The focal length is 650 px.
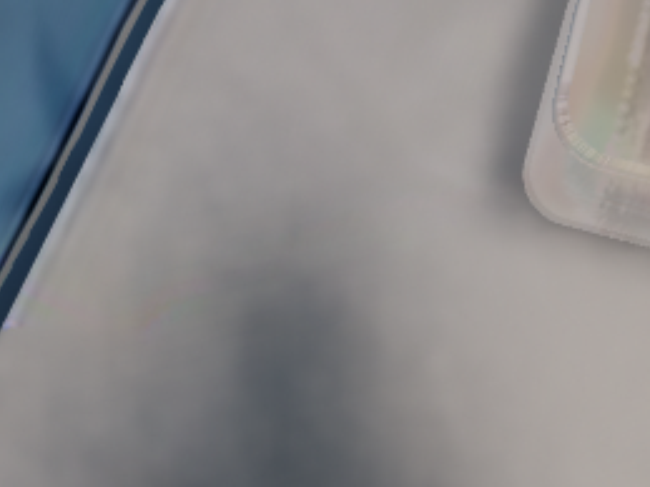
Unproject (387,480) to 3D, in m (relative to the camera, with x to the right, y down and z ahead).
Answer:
(0.016, 0.060, 0.156)

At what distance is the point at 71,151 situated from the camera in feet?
0.649

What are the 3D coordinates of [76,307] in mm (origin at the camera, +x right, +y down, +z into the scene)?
(-65, 17, 169)

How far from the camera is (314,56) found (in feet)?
0.605

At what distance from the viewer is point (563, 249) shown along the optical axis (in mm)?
170

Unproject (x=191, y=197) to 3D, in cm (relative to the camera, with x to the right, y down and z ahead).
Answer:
(-3.5, -1.1, 17.6)

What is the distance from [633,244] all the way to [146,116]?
0.424ft

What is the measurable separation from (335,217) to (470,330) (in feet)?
0.148

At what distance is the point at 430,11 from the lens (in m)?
0.186

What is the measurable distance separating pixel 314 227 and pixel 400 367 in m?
0.042

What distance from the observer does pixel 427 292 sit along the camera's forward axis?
0.551 ft

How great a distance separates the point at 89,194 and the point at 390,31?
0.293 feet

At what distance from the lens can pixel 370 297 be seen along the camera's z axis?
0.168m

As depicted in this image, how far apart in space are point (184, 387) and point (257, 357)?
2.0cm

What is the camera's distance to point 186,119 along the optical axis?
0.181 meters

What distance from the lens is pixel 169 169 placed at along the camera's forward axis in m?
0.178

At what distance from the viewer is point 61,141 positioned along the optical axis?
0.629 feet
